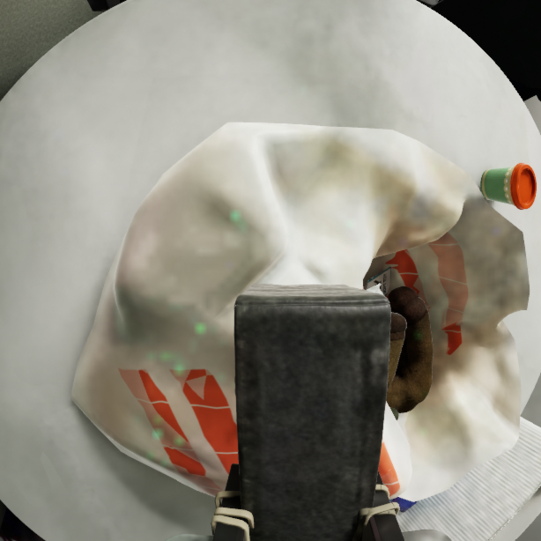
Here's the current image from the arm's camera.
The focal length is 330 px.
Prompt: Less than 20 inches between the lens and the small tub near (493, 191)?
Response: Yes.

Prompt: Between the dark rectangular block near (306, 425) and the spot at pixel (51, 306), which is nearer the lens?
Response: The dark rectangular block near (306, 425).

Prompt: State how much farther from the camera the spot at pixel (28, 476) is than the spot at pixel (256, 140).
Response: Around 3.4 inches.

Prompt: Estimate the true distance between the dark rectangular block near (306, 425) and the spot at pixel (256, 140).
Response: Around 5.3 inches.

